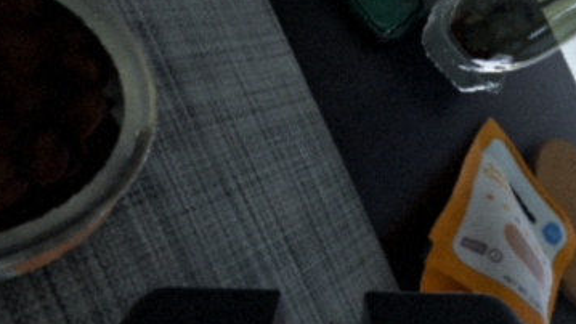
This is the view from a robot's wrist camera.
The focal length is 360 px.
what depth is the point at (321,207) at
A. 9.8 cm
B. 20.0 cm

B. 20.0 cm

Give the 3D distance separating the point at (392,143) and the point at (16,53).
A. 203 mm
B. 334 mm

A. 203 mm

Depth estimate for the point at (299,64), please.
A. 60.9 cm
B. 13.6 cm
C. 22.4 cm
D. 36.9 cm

C. 22.4 cm

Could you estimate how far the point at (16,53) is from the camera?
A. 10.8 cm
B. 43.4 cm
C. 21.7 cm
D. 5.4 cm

A. 10.8 cm

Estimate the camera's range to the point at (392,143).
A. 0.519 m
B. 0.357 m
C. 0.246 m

C. 0.246 m

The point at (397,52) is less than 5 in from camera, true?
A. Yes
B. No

B. No

